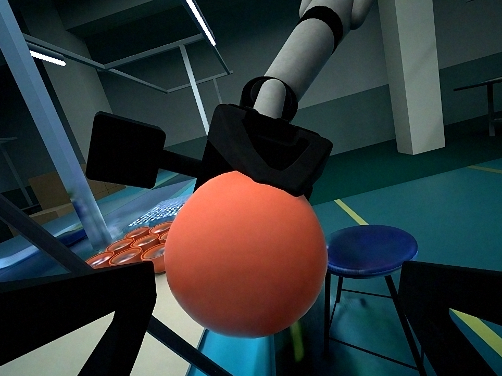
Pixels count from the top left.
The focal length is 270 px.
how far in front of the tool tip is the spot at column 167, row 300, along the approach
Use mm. Roughly 236 mm
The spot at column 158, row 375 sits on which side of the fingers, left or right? Left
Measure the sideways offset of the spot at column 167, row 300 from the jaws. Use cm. Left 12.4 cm
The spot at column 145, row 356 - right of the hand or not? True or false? False
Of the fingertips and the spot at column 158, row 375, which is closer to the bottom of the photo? The spot at column 158, row 375
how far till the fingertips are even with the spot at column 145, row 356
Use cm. Roughly 14.3 cm
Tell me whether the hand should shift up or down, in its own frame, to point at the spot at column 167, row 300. Down
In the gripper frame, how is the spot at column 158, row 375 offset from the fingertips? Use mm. Left 93 mm / down 162 mm / forward 116 mm
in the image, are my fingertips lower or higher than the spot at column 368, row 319 Higher
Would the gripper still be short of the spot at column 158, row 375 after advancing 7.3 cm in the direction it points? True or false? True
